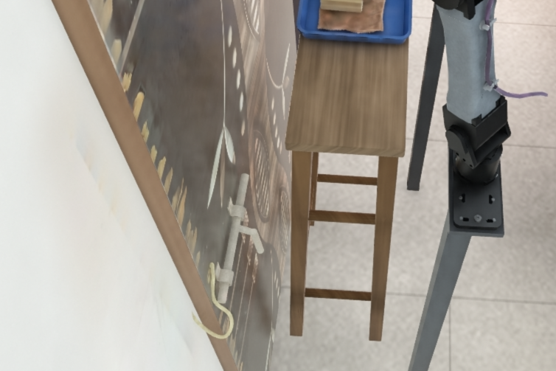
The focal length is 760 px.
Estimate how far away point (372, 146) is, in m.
1.438
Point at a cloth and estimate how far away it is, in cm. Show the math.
Position in the image: (369, 18)
Edges: (319, 9), (382, 15)
Apparent size = √((382 − 319)² + (15 − 9)²) = 63 px
Actual size ≈ 13.5 cm
Depth = focal length × actual size ÷ apparent size = 760 × 13.5 ÷ 63 = 162.9 cm
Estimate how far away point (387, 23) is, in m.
1.610
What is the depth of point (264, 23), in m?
1.726
